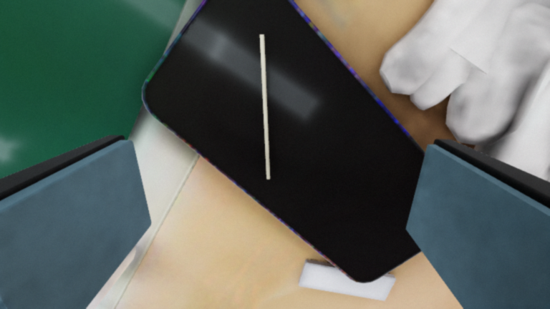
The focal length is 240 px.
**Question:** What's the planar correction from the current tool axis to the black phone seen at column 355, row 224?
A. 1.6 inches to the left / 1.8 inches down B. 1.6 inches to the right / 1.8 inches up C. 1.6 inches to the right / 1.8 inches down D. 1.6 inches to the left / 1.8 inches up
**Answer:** C

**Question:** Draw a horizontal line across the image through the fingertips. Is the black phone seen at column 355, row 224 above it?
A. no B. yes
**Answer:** A

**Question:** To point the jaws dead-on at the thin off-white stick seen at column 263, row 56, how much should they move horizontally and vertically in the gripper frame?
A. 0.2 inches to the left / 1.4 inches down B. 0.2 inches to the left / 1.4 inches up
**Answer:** B

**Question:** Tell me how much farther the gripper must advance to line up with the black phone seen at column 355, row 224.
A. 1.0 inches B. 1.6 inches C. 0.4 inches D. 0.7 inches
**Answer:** B

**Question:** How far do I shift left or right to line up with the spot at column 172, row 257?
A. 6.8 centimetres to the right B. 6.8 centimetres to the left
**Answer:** B

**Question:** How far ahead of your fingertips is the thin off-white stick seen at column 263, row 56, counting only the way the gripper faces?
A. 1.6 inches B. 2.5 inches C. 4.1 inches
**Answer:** A

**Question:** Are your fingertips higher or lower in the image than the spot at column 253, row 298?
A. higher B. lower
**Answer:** A

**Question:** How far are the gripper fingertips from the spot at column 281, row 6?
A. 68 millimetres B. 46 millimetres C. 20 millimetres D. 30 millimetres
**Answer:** A

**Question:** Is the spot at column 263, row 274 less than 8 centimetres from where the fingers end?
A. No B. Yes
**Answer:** A

